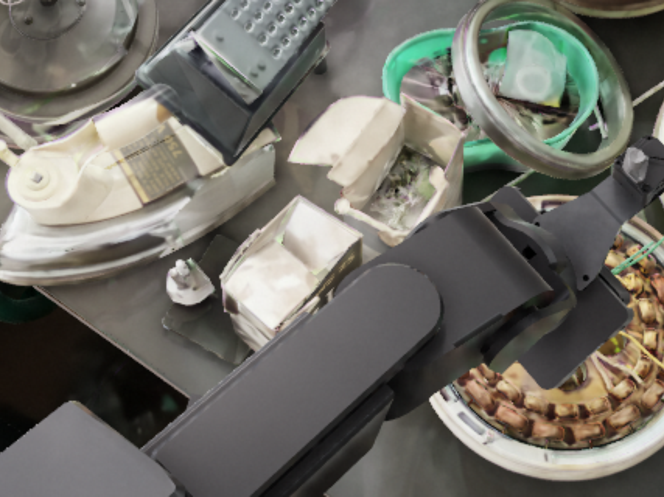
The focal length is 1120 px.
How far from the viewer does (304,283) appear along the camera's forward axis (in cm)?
71.6

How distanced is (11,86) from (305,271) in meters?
0.308

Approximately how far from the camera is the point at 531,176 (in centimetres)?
87.1

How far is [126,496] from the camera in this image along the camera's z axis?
1.344ft

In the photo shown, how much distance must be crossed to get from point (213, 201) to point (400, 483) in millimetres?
254

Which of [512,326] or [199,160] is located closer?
[512,326]

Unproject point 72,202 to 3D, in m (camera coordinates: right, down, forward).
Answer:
(-0.186, -0.033, 0.795)

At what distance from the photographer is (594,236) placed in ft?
1.981

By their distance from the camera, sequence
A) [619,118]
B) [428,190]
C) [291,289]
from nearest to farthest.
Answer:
[291,289]
[428,190]
[619,118]

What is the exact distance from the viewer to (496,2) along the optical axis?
84.3 cm

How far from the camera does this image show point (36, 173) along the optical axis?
786 mm

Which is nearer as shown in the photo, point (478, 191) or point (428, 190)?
point (428, 190)

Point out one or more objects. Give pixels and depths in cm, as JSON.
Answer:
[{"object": "dark grey box", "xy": [241, 79], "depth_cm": 76.4}, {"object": "translucent packet", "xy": [546, 64], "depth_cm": 83.2}, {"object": "clothes iron", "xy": [143, 201], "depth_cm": 83.1}, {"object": "grey metal ring", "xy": [619, 126], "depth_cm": 85.1}]

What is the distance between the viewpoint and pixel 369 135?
761 mm

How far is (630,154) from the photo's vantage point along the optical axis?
0.573 metres

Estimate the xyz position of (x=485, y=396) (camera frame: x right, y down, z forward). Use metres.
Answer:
(0.103, 0.100, 0.751)

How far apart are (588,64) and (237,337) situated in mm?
332

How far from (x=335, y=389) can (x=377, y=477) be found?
13.29 inches
